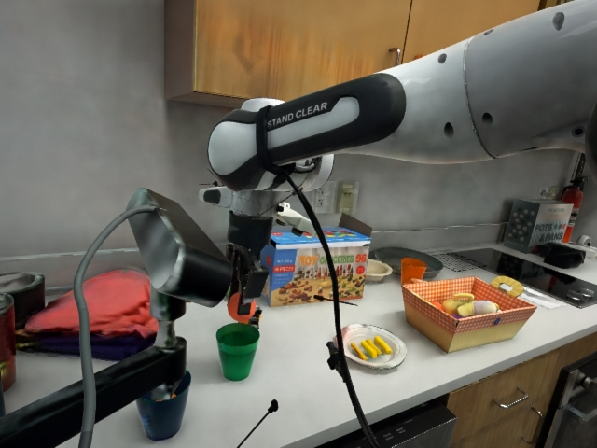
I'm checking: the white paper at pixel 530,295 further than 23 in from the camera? Yes
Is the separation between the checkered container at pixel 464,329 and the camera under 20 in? No
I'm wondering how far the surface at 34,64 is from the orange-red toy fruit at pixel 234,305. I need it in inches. ~26.6 in
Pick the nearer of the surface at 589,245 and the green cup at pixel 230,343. The green cup at pixel 230,343
